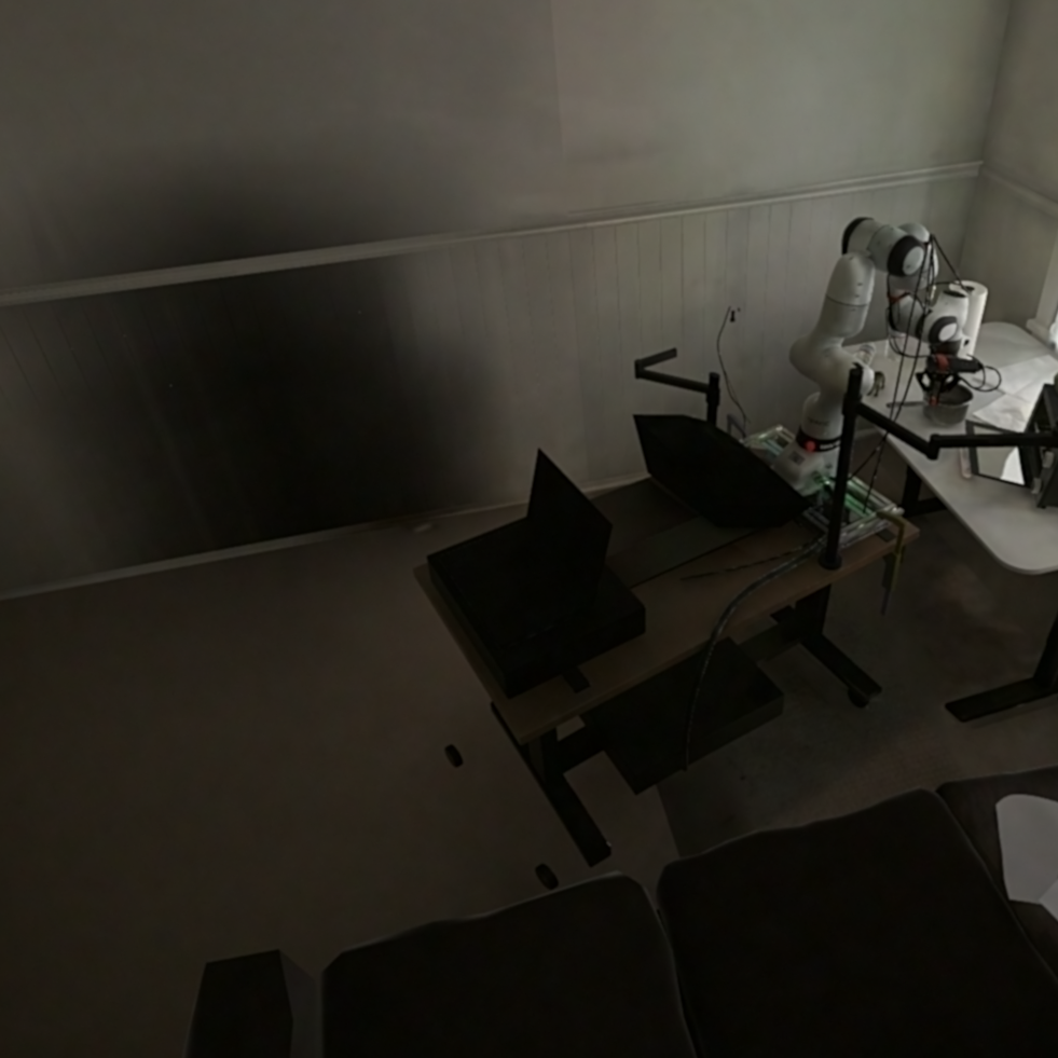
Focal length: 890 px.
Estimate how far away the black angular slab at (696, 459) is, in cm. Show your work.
True size ≈ 51.8 cm
Opposite edges: (638, 414), (782, 526)
Size in the image = √((782 - 638)² + (526 - 414)²) = 182 px
Distance = focal length · true size / size in the image = 890 · 51.8 / 182 = 253.3 cm
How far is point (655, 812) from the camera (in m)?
2.541
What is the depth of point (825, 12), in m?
2.969
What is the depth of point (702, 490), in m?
2.366
